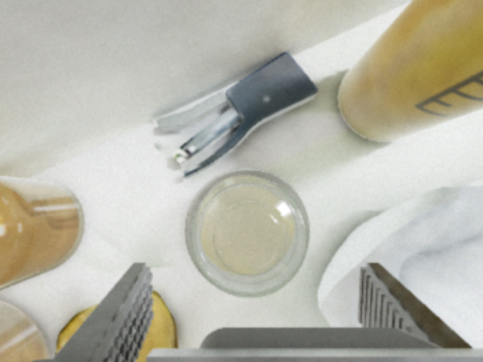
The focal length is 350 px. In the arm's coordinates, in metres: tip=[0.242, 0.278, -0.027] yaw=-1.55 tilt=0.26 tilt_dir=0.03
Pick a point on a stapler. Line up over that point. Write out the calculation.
Stapler: pixel (266, 92)
Where the gripper would land: (251, 263)
Error right in the picture ≈ 0.018 m
Error up in the picture ≈ 0.123 m
Picture right, in the arm's axes = (cos(yaw), sin(yaw)) = (cos(-1.55), sin(-1.55)) = (0.021, -1.000)
Picture up, in the arm's axes = (-sin(yaw), cos(yaw)) = (1.000, 0.021)
Move = error right × picture right + error up × picture up = 0.018 × (0.021, -1.000) + 0.123 × (1.000, 0.021) = (0.123, -0.015) m
Target = tip + move = (0.242, 0.278) + (0.123, -0.015) = (0.365, 0.263) m
Length of the move = √(0.123² + (-0.015)²) = 0.124 m
Already lined up (within 0.02 m)? 0.124 ≥ 0.02, so no
